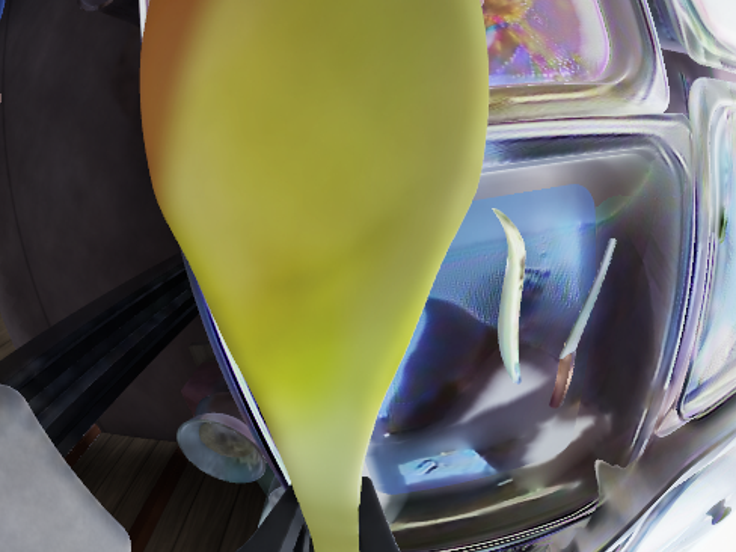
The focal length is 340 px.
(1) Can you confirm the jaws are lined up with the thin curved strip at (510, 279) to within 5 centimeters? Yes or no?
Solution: no
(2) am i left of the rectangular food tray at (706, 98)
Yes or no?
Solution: yes
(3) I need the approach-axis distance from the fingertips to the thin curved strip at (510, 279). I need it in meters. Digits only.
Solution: 0.116
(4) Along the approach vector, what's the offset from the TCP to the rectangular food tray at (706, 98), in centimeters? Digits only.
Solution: 6.1
